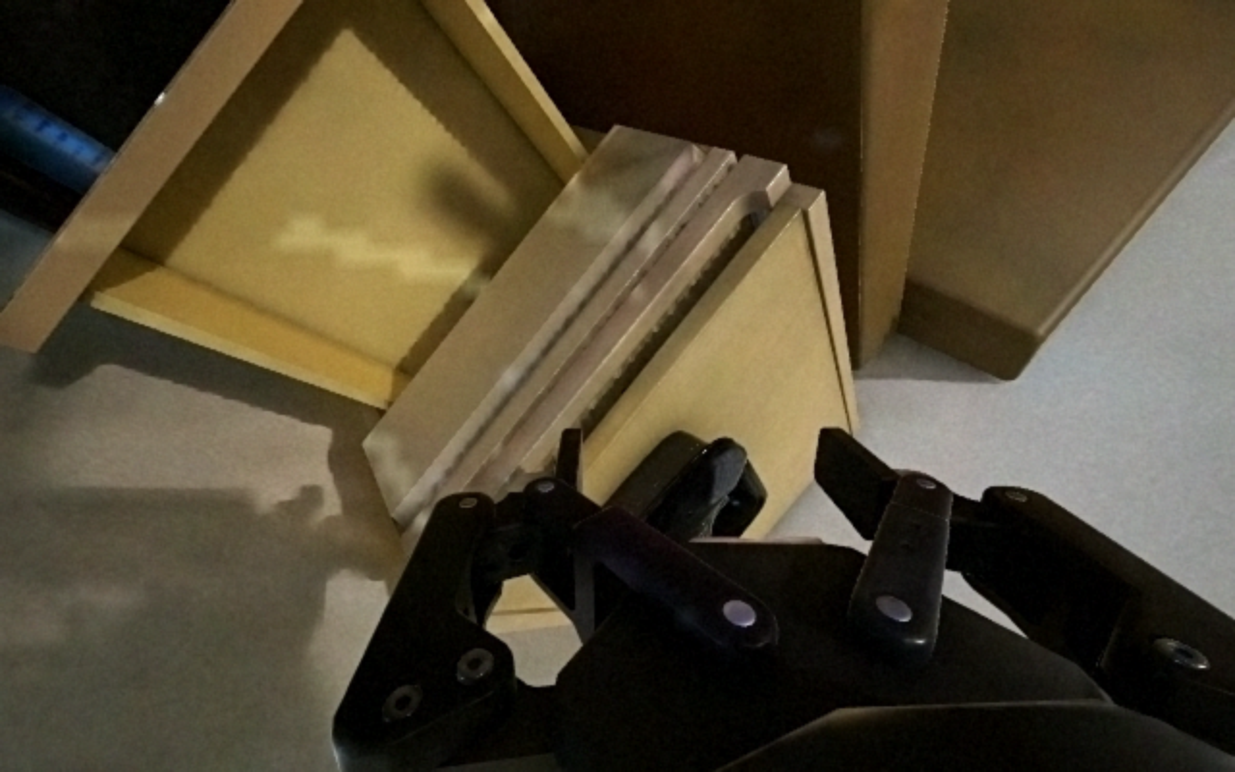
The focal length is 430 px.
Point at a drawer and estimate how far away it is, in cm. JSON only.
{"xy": [558, 280], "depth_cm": 35.3}
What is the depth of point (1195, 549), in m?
0.50
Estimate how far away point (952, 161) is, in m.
0.64
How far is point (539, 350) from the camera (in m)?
0.34
